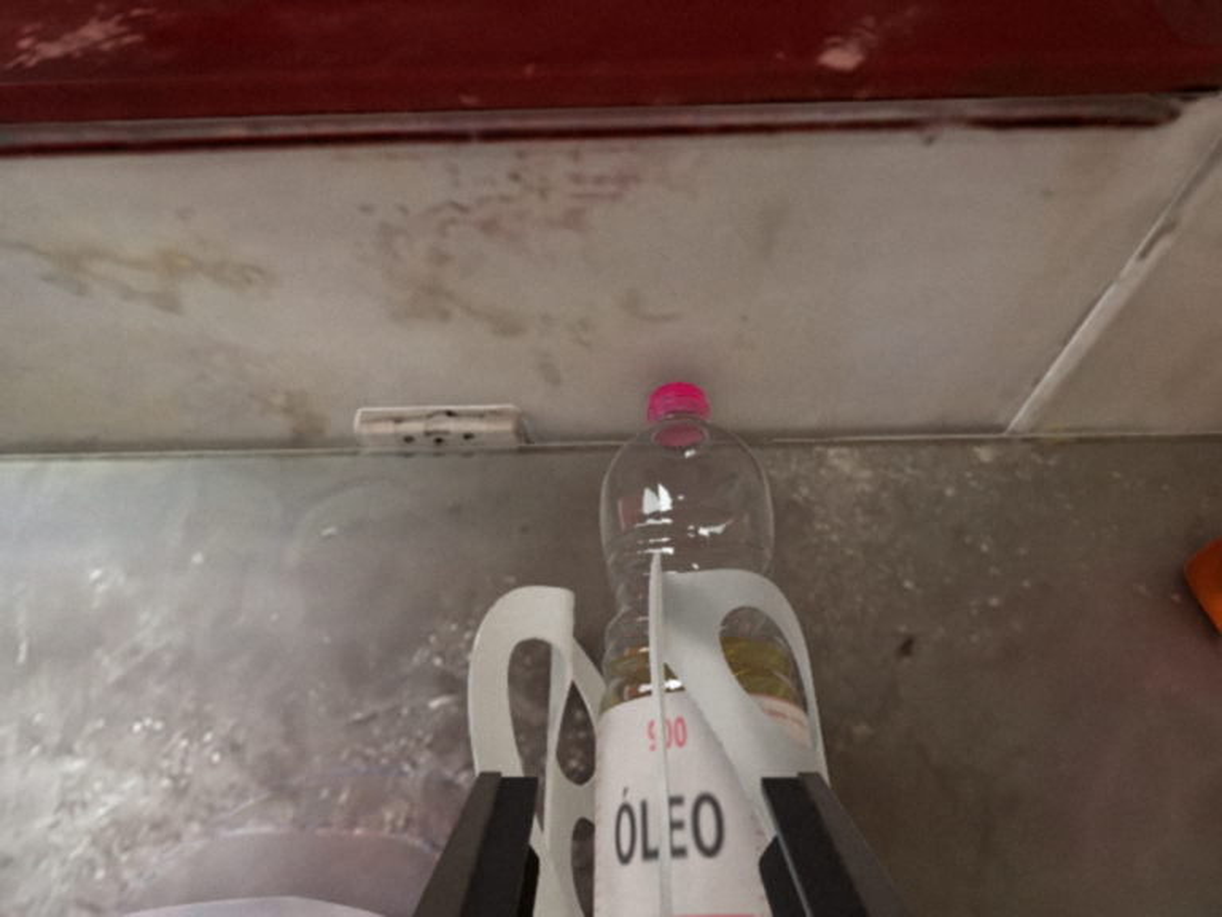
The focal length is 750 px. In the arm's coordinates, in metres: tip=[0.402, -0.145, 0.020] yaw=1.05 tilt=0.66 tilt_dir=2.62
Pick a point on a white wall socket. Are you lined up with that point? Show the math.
White wall socket: at (408, 422)
Spot straight below the gripper: (636, 852)
Offset right in the image ≈ -0.106 m
Offset up in the image ≈ 0.191 m
Image right, in the arm's axes = (cos(yaw), sin(yaw)) = (cos(1.05), sin(1.05)) = (0.498, 0.867)
Image up, in the arm's axes = (-sin(yaw), cos(yaw)) = (-0.867, 0.498)
Move = offset right · image right + offset up · image up = -0.106 · (0.498, 0.867) + 0.191 · (-0.867, 0.498) = (-0.218, 0.003) m
Target = tip + move = (0.402, -0.145) + (-0.218, 0.003) = (0.184, -0.142) m
Distance to move = √((-0.218)² + 0.003²) = 0.218 m
Lined up (within 0.02 m)? 0.218 ≥ 0.02, so no
